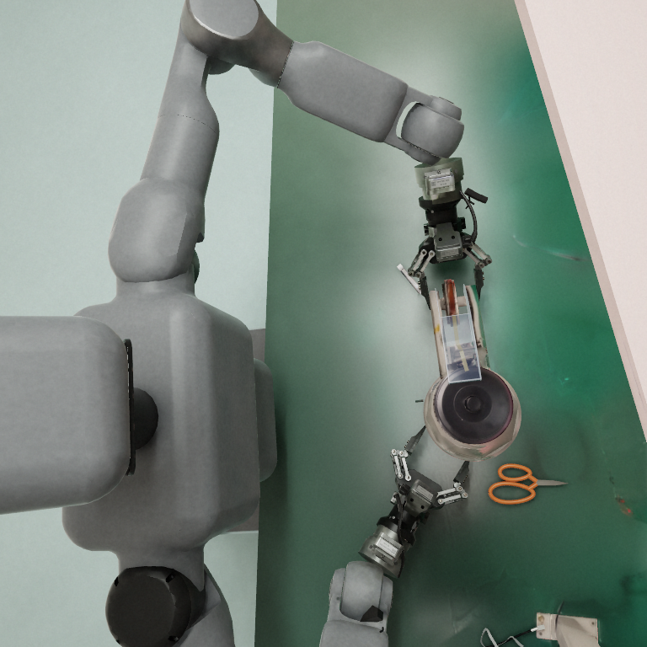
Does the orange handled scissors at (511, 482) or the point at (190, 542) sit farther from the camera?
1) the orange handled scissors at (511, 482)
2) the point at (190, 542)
1) the orange handled scissors at (511, 482)
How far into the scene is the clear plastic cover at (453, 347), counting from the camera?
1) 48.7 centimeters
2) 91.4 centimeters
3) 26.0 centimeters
2) 91.4 centimeters
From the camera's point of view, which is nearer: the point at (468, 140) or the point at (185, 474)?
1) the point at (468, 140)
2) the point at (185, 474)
2) the point at (185, 474)
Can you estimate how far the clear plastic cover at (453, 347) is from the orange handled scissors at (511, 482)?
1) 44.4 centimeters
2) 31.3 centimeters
2) 31.3 centimeters
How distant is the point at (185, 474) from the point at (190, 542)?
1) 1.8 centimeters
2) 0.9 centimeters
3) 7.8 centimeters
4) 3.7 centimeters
3) 7.8 centimeters
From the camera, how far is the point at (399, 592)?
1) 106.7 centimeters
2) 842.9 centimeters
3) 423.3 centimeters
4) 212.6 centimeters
1) 106.7 centimeters
